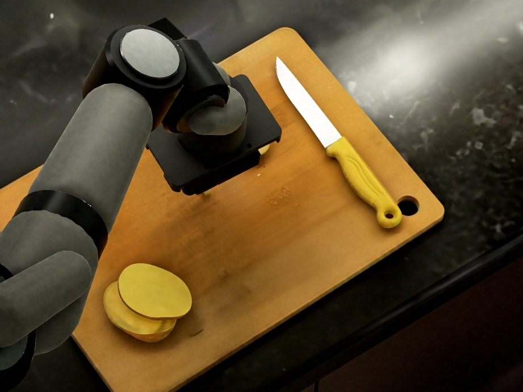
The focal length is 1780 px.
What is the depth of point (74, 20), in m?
1.64
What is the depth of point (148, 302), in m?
1.47
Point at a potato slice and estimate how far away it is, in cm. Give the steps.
Location: (111, 305)
Edge pixels: (103, 295), (163, 333)
Apparent size = √((163 - 103)² + (333 - 295)²) = 71 px
Real size ≈ 5.9 cm
Distance from the camera = focal length × real size / apparent size = 1780 × 5.9 / 71 = 147.9 cm
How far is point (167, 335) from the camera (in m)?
1.48
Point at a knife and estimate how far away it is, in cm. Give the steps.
Location: (355, 165)
Edge pixels: (324, 150), (342, 136)
Apparent size = √((342 - 324)² + (150 - 136)²) = 23 px
Real size ≈ 2.1 cm
Distance from the camera = focal length × real size / apparent size = 1780 × 2.1 / 23 = 162.5 cm
